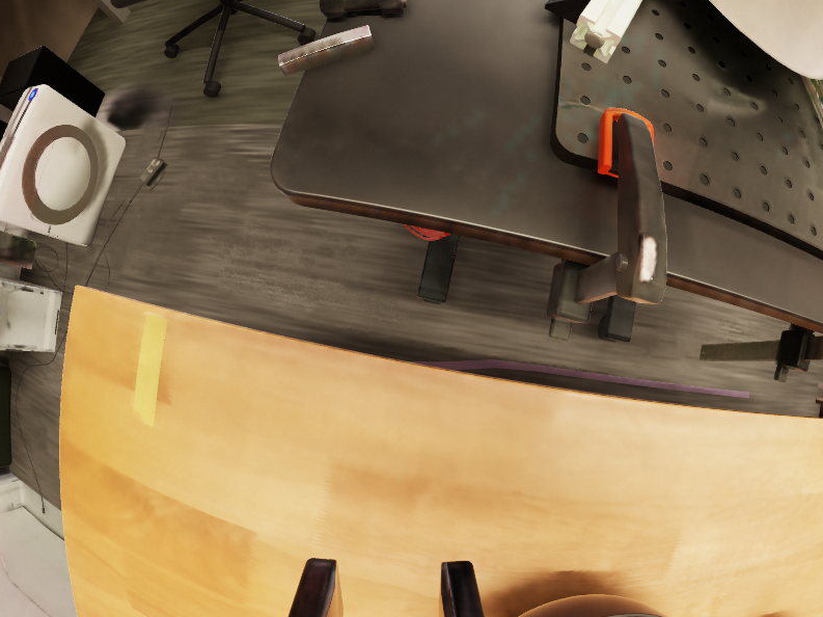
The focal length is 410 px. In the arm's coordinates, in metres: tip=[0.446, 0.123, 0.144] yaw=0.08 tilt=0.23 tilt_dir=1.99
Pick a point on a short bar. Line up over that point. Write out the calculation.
Short bar: pixel (324, 55)
Going straight down, the gripper lands at: (422, 440)
Gap right in the picture ≈ -0.053 m
Gap up in the picture ≈ 0.228 m
Picture right, in the arm's axes = (cos(yaw), sin(yaw)) = (cos(0.08), sin(0.08)) = (0.997, 0.080)
Picture up, in the arm's axes = (-sin(yaw), cos(yaw)) = (-0.080, 0.997)
Move = gap right · picture right + gap up · picture up = -0.053 · (0.997, 0.080) + 0.228 · (-0.080, 0.997) = (-0.071, 0.223) m
Target = tip + move = (0.446, 0.123) + (-0.071, 0.223) = (0.375, 0.346) m
Length of the move = √((-0.071)² + 0.223²) = 0.234 m
Already lined up (within 0.02 m)? 0.234 ≥ 0.02, so no
